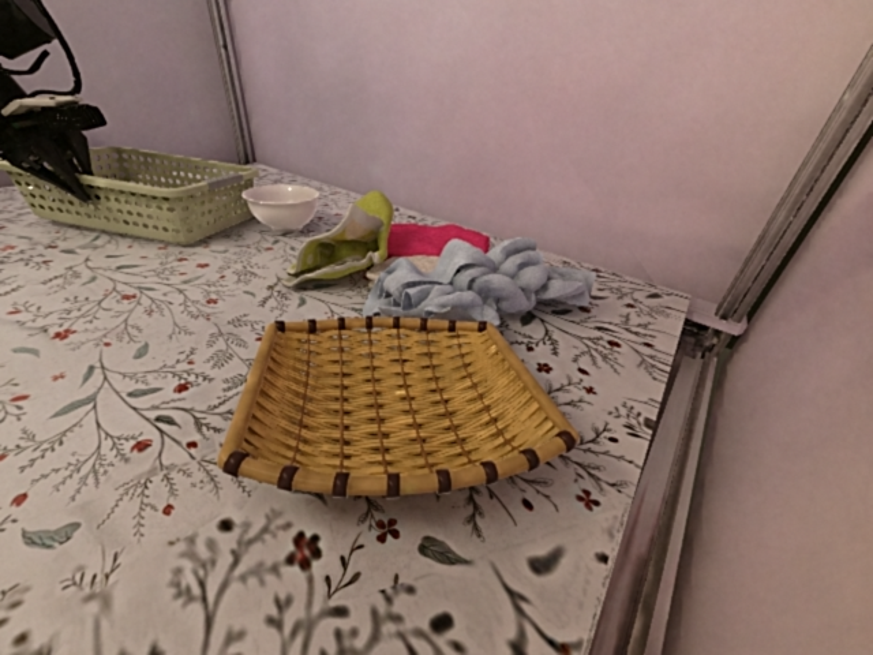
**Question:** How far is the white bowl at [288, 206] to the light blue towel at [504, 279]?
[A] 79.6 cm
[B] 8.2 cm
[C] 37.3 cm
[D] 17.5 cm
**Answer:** [C] 37.3 cm

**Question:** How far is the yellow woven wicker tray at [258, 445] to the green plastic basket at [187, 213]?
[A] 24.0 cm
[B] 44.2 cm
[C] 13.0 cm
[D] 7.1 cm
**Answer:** [B] 44.2 cm

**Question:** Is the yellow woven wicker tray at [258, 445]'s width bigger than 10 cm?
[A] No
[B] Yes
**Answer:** [B] Yes

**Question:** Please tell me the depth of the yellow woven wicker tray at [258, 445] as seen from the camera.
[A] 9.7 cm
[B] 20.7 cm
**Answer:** [B] 20.7 cm

